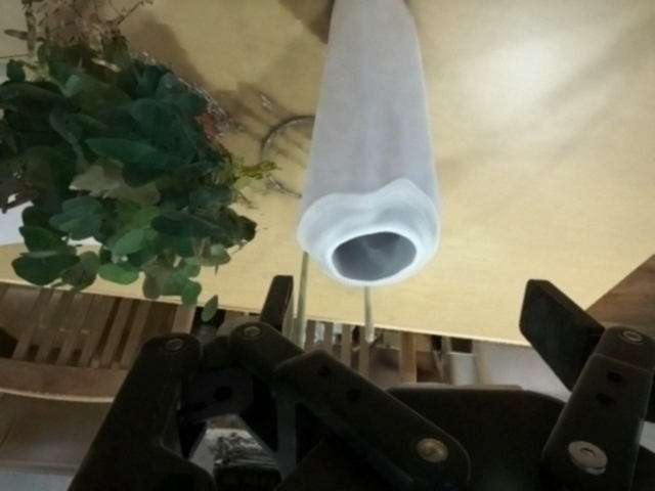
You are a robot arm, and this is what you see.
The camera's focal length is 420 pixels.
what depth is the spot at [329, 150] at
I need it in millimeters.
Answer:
227 mm
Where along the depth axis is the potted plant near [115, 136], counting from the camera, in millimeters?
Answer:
251 mm
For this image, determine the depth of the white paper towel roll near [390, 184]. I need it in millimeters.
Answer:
197 mm
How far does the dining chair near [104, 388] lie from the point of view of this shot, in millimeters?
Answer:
900 mm
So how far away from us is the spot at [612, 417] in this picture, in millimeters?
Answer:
77 mm
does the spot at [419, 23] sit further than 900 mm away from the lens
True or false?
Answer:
false
